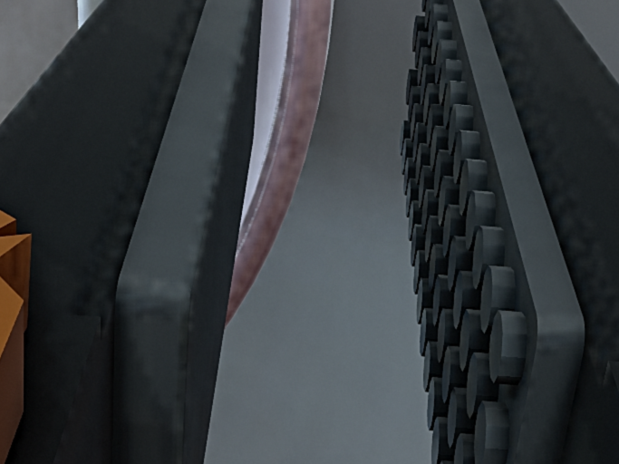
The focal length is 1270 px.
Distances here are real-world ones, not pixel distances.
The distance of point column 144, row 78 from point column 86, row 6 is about 1.8in.
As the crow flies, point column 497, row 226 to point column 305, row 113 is 2.3in.
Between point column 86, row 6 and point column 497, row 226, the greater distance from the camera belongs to point column 86, row 6.
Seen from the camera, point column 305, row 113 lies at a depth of 4.7in.
